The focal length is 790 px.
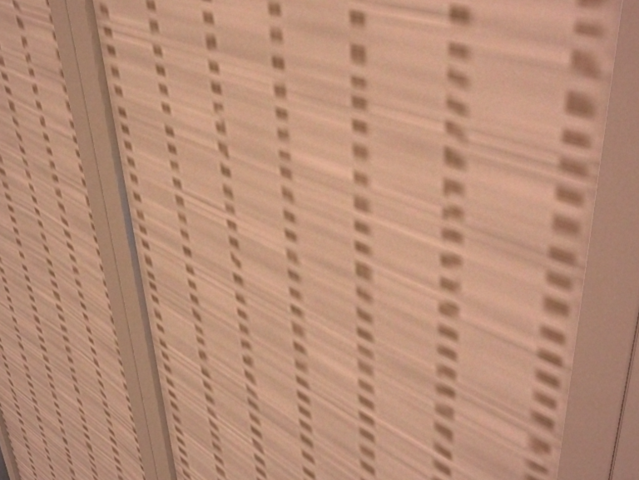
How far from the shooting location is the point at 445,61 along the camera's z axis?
1.332 feet

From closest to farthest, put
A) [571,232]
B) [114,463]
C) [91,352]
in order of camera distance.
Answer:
[571,232], [91,352], [114,463]

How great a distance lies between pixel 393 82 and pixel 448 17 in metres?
0.053

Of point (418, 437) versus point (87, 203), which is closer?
point (418, 437)

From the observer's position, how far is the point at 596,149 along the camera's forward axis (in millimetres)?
365

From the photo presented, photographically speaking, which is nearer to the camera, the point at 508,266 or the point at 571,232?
the point at 571,232

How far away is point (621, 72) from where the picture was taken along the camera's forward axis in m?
0.334

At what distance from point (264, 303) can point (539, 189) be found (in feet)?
0.919

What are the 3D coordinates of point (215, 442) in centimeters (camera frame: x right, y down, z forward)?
(-10.3, 20.0, 78.2)

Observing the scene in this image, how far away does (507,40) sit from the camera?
1.234 feet

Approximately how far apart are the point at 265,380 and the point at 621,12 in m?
0.433

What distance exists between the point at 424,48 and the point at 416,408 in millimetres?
244

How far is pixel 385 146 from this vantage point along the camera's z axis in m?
0.459

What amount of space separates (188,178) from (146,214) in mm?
93

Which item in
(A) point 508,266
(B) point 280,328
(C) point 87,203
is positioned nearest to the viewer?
(A) point 508,266

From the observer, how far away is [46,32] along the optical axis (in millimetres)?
710

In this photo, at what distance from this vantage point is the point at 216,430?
0.768 m

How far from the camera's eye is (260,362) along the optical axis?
65.7 cm

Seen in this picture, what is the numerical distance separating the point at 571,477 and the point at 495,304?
10.6 cm

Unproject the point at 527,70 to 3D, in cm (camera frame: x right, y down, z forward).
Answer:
(9.9, -8.0, 37.4)

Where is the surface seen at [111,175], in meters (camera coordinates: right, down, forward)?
(-0.186, -0.057, 0.706)

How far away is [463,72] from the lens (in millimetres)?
401

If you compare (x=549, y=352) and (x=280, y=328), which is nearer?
(x=549, y=352)
